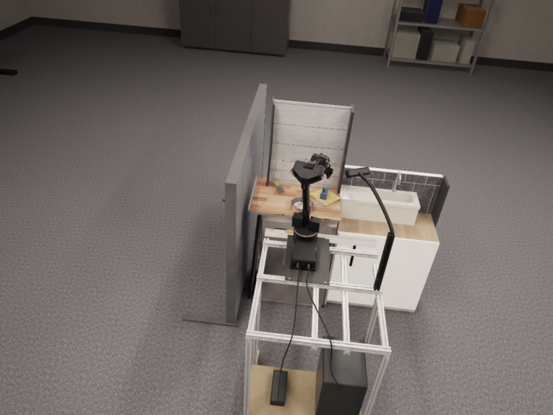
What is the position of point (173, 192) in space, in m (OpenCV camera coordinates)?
(-0.705, -0.102, 3.049)

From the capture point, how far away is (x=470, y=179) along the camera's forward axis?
11.259 ft

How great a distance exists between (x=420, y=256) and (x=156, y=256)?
4.693 feet

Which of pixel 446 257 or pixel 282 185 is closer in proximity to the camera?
pixel 282 185

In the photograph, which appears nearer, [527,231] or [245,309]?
[245,309]

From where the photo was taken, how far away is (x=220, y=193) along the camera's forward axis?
3.078 metres

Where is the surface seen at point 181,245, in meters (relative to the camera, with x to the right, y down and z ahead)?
(-0.559, 0.224, 2.622)

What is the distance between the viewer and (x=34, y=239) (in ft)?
8.497

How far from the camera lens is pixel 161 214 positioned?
9.332 ft

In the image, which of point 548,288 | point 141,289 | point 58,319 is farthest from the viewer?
point 548,288

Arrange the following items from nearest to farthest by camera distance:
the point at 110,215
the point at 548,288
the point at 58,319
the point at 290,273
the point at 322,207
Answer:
the point at 290,273 < the point at 322,207 < the point at 58,319 < the point at 548,288 < the point at 110,215

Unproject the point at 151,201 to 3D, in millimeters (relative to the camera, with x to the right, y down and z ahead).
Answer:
(-829, -38, 2949)

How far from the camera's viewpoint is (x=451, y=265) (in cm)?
262.7

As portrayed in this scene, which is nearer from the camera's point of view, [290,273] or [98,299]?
[290,273]

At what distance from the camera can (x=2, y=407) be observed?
70.20 inches

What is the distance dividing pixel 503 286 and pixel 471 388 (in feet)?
2.505

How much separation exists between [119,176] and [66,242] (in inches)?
28.73

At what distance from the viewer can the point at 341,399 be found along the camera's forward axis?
5.320 feet

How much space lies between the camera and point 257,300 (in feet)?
5.098

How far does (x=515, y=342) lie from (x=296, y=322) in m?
1.085

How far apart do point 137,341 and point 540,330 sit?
2003 millimetres

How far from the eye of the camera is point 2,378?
1883mm

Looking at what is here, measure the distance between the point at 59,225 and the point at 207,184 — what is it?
3.233ft
